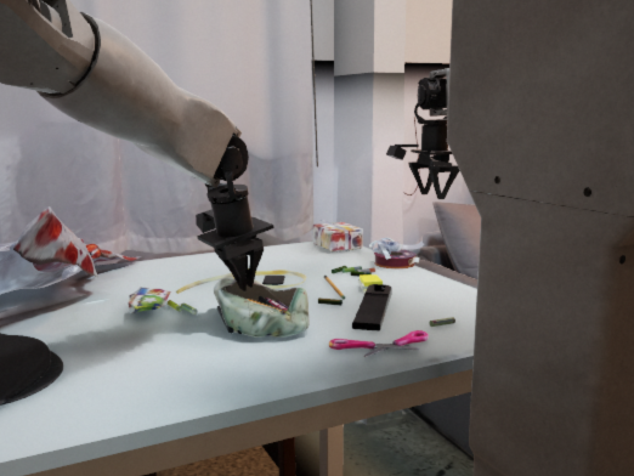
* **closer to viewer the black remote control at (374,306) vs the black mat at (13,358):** black mat
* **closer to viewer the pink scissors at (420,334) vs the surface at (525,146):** surface at (525,146)
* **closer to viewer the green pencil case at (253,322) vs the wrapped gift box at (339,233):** green pencil case
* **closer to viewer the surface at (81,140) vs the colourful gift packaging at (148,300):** colourful gift packaging at (148,300)
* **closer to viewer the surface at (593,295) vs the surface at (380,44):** surface at (593,295)
